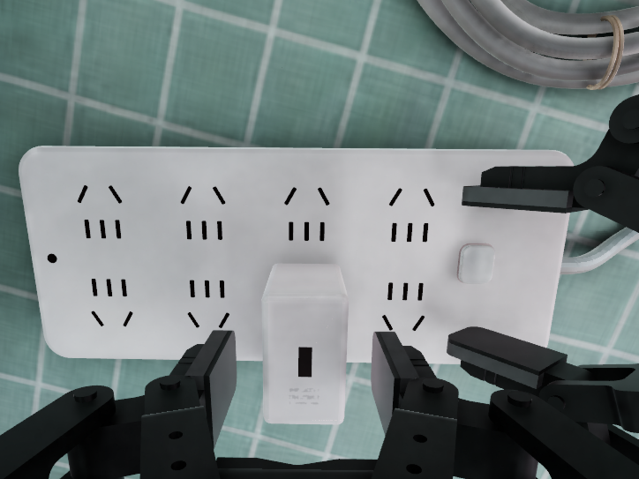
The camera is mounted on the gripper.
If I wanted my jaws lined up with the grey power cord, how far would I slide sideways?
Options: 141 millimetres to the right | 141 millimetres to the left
141 millimetres to the right
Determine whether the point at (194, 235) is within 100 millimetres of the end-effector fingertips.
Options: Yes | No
Yes
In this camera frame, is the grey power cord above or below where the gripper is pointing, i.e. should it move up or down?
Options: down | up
up
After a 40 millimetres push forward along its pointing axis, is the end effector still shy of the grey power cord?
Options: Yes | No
Yes
